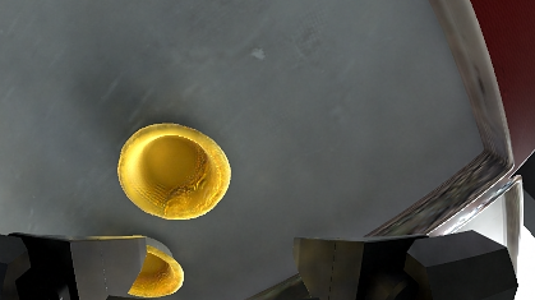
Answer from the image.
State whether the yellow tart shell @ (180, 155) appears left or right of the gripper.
Left
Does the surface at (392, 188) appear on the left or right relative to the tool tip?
Right
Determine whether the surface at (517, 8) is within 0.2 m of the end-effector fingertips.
No
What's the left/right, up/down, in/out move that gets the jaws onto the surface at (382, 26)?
Right 0.091 m, up 0.117 m, forward 0.009 m
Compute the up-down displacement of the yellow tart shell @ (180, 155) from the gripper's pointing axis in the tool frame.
Up 0.042 m
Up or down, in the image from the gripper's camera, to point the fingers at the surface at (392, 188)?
Up
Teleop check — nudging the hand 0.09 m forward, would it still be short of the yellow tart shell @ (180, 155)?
No
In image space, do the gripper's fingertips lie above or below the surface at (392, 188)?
Below
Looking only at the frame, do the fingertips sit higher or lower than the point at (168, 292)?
Higher
